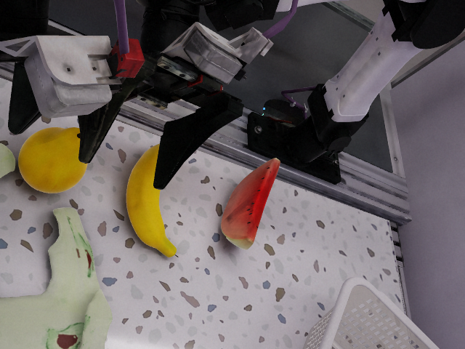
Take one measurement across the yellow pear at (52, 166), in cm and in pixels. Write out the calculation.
Actual size: about 7.4 cm
Edge pixels: (45, 128), (58, 192)
Size in the image = sqrt((58 - 45)^2 + (192 - 128)^2) = 65 px
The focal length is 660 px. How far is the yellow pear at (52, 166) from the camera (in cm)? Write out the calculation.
Distance = focal length * actual size / size in the image = 660 * 7.4 / 65 = 75.1 cm
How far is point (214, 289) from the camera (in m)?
0.87
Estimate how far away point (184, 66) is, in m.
0.63
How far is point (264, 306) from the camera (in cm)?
90.6
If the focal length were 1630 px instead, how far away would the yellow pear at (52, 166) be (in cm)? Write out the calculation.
Distance = focal length * actual size / size in the image = 1630 * 7.4 / 65 = 185.6 cm
